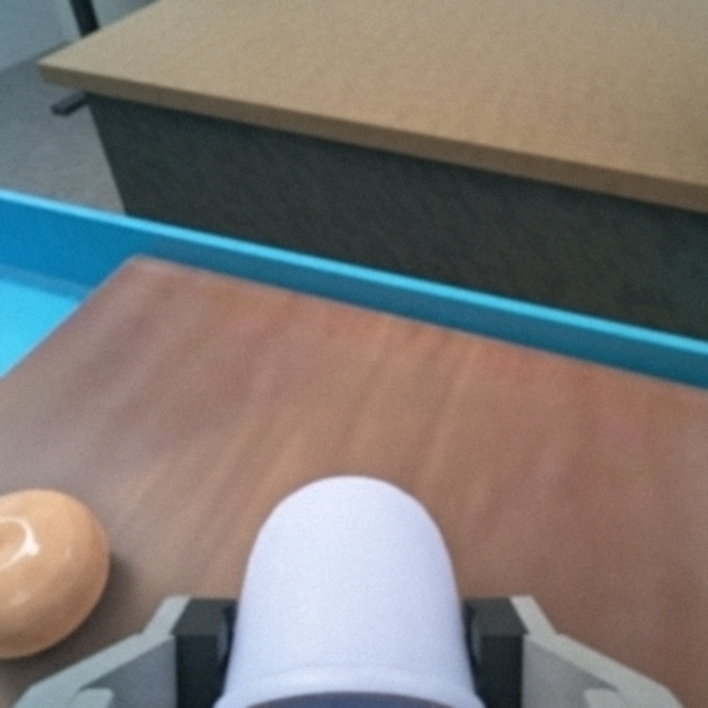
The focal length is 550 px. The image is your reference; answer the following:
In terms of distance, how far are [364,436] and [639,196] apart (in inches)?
19.15

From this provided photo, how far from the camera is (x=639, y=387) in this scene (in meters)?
0.208

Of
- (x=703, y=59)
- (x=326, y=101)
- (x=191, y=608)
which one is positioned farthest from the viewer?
(x=703, y=59)

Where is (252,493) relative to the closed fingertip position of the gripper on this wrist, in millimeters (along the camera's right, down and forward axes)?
(-32, -15, 55)

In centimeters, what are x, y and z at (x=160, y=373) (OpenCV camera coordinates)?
(-7.6, 0.8, 21.4)

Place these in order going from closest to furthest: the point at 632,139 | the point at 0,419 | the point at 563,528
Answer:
the point at 563,528 < the point at 0,419 < the point at 632,139

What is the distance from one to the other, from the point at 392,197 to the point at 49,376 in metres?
0.541

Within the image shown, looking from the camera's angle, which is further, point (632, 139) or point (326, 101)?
point (326, 101)

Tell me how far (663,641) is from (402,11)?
3.301 feet

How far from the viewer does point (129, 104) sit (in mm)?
758

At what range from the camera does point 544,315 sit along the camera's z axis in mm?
217

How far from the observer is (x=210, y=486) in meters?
0.179

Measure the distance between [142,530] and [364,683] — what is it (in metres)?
0.107

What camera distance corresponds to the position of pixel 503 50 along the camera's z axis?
0.778 metres

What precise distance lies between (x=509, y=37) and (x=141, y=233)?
2.531 ft

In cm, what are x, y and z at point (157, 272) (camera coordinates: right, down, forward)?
(-9.3, -3.8, 25.9)

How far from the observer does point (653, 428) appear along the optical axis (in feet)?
0.640

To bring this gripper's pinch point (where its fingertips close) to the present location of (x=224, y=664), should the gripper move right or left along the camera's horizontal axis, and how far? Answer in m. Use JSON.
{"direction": "left", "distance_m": 0.025}

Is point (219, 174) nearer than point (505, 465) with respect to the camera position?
No

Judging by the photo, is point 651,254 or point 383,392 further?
point 651,254

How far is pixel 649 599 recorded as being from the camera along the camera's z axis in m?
0.154

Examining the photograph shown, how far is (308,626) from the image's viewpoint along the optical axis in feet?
0.310

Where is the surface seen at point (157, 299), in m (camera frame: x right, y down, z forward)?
(-0.088, -0.025, 0.245)

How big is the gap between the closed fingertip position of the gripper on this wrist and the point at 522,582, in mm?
61

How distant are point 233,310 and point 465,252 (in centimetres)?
50.7

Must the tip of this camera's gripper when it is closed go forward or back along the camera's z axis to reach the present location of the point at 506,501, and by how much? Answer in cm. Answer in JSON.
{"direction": "forward", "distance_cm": 5.3}

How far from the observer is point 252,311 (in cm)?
23.9
